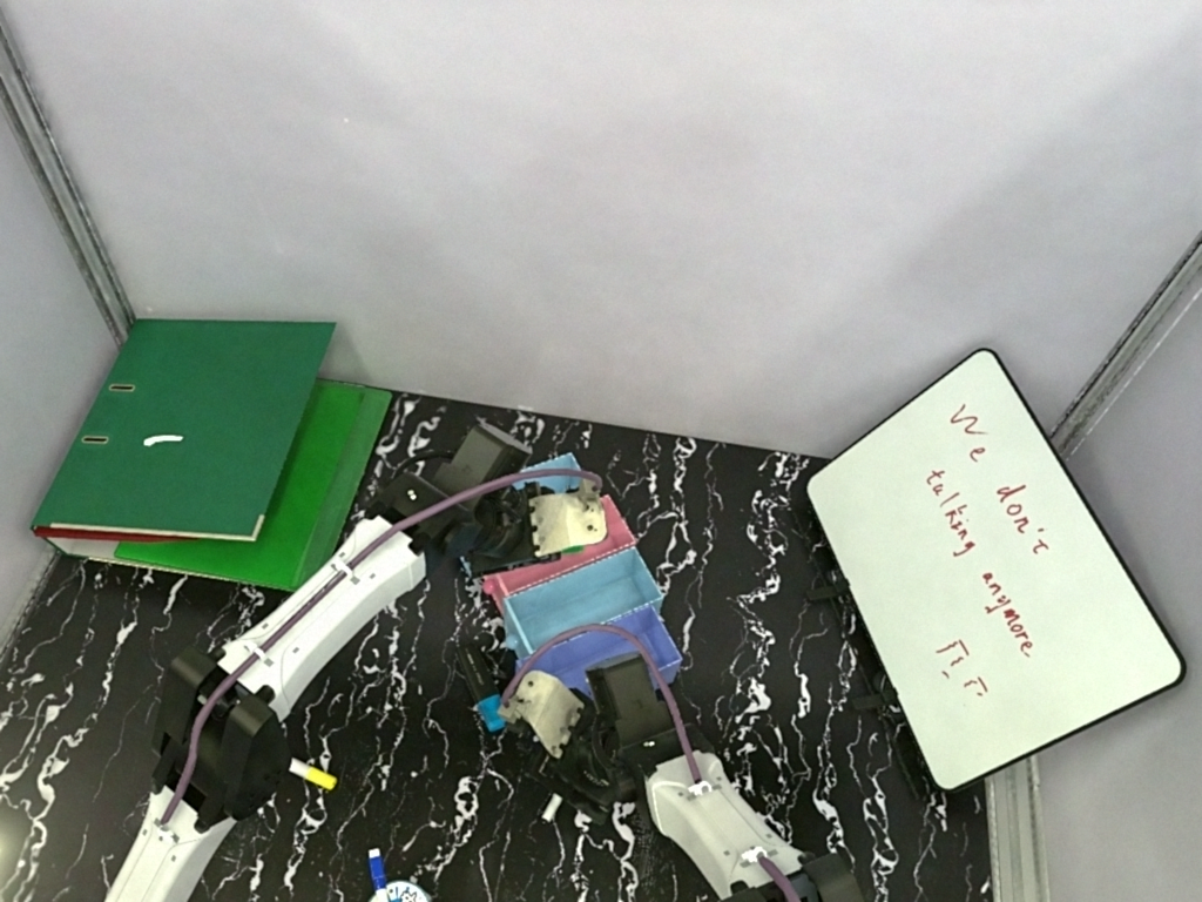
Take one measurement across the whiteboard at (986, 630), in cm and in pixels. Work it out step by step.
Real span ≈ 41.6 cm
Edge pixels: (865, 433), (1056, 744)
Span in pixels = √((1056 − 865)² + (744 − 433)²) = 365 px
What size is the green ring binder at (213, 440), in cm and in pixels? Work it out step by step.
Real span ≈ 34.1 cm
Edge pixels: (84, 420), (365, 465)
Span in pixels = √((365 − 84)² + (465 − 420)²) = 285 px
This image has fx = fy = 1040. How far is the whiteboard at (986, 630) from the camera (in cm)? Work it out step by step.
Depth = focal length × real span ÷ span in pixels = 1040 × 41.6 ÷ 365 = 118.5 cm
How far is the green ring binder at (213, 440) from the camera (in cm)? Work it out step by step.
Depth = focal length × real span ÷ span in pixels = 1040 × 34.1 ÷ 285 = 124.4 cm
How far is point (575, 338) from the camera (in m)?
1.296
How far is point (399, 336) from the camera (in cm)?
134.0
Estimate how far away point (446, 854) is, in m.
1.086
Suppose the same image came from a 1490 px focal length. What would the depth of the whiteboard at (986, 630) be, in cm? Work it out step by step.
Depth = focal length × real span ÷ span in pixels = 1490 × 41.6 ÷ 365 = 169.8 cm
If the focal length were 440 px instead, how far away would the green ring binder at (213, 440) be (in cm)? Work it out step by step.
Depth = focal length × real span ÷ span in pixels = 440 × 34.1 ÷ 285 = 52.6 cm
